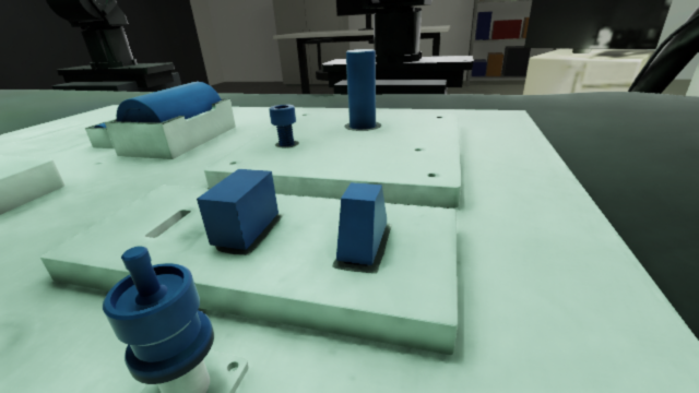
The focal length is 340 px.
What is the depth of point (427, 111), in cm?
26.1
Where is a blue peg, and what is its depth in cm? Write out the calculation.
Location: (363, 83)
Opposite edges: (360, 49), (360, 129)
Size in the image = 129 − 49 = 80 px
Physical size ≈ 4.3 cm
Depth = focal length × physical size / size in the image = 340 × 4.3 / 80 = 18.3 cm
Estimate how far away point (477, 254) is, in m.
0.103
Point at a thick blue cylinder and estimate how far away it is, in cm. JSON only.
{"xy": [145, 109], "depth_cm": 18.7}
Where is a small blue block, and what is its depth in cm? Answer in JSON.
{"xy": [238, 204], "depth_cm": 9.0}
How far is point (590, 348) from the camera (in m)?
0.073
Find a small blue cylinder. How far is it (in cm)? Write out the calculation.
Location: (288, 117)
Opposite edges: (282, 104), (282, 146)
Size in the image = 146 − 104 = 42 px
Physical size ≈ 2.1 cm
Depth = focal length × physical size / size in the image = 340 × 2.1 / 42 = 17.0 cm
